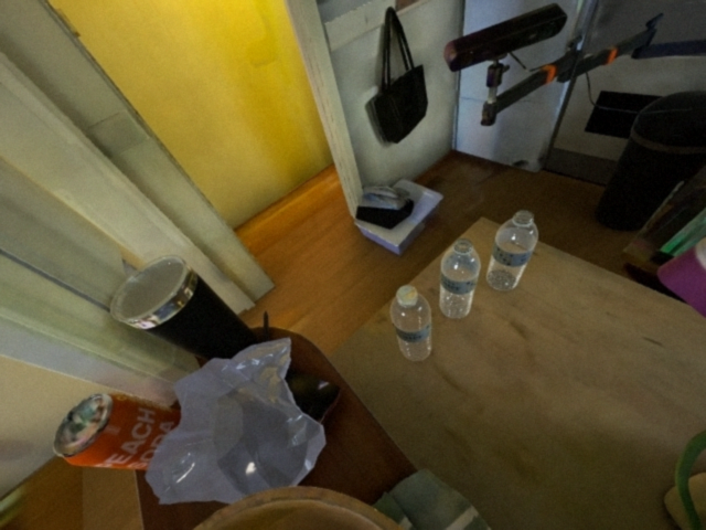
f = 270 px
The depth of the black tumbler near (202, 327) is 32.3 cm.
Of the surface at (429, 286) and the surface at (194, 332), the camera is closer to the surface at (194, 332).
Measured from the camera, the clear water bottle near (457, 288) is 45.1 cm away.
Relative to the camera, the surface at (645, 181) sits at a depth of 129.8 cm.
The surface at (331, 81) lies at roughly 141.1 cm from the camera.
